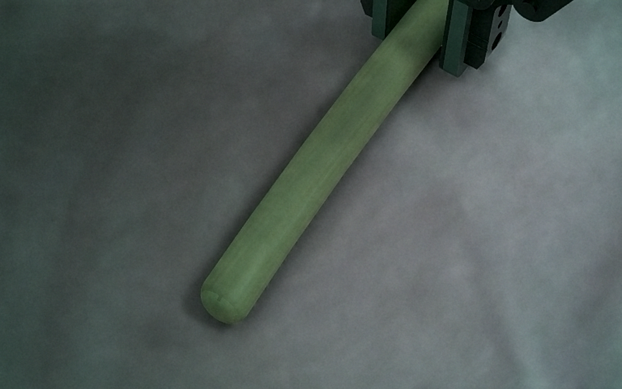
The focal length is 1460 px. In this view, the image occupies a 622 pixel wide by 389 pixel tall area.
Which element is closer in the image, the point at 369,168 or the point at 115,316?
the point at 115,316

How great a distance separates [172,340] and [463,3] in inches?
5.23

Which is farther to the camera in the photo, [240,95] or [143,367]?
[240,95]

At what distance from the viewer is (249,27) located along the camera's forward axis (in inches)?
19.09

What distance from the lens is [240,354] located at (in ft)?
1.36

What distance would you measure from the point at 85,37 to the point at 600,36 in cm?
17.1

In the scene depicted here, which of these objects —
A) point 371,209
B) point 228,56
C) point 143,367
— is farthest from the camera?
point 228,56

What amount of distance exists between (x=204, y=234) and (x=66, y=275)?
0.04m

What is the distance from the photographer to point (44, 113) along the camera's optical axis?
1.520 feet

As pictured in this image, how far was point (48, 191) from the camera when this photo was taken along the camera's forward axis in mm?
446

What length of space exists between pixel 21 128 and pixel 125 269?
63 mm

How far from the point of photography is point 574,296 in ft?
1.40

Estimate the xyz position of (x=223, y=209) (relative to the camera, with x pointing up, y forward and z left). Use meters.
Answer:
(-0.005, 0.444, 0.027)

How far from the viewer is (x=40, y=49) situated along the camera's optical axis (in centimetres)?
47.8

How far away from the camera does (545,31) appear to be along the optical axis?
1.594 ft

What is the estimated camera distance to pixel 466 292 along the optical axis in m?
0.43

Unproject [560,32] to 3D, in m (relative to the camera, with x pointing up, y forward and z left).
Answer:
(0.054, 0.486, -0.083)
